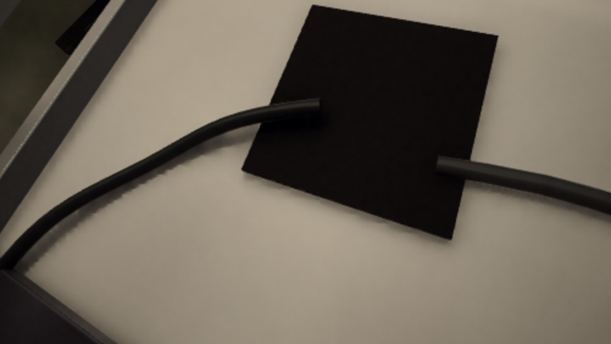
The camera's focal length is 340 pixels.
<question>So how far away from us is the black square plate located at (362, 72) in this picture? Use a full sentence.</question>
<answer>The depth at the black square plate located at (362, 72) is 5.0 in.</answer>
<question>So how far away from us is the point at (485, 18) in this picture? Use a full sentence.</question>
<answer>The depth at the point at (485, 18) is 5.0 in.</answer>
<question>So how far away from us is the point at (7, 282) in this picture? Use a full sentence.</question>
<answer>The depth at the point at (7, 282) is 4.9 in.</answer>
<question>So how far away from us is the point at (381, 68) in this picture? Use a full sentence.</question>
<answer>The depth at the point at (381, 68) is 4.9 in.</answer>
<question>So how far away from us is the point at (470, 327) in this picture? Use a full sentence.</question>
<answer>The depth at the point at (470, 327) is 3.8 in.</answer>
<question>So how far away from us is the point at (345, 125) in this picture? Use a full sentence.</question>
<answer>The depth at the point at (345, 125) is 4.8 in.</answer>
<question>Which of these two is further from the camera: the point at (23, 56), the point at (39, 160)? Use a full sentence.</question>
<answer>Seen from the camera, of the point at (23, 56) and the point at (39, 160) the further one is the point at (23, 56).</answer>
